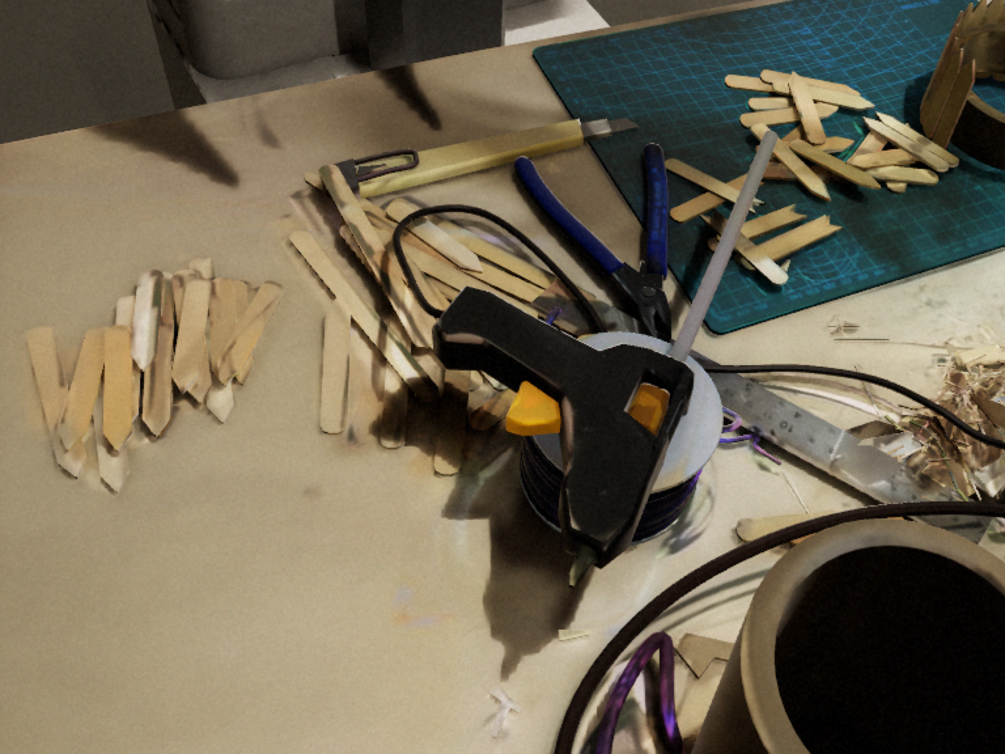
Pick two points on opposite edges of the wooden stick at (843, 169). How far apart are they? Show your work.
Physical size ≈ 5.7 cm
Edge pixels: (790, 143), (880, 188)
Apparent size = √((880 - 790)² + (188 - 143)²) = 101 px
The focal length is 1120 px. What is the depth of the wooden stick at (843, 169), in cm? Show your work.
Depth = focal length · physical size / apparent size = 1120 · 5.7 / 101 = 63.2 cm
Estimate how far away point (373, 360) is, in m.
0.506
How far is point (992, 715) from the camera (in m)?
0.343
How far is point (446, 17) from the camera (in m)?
1.201
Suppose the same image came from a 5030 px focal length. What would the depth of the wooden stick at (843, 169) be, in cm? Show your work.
Depth = focal length · physical size / apparent size = 5030 · 5.7 / 101 = 283.9 cm
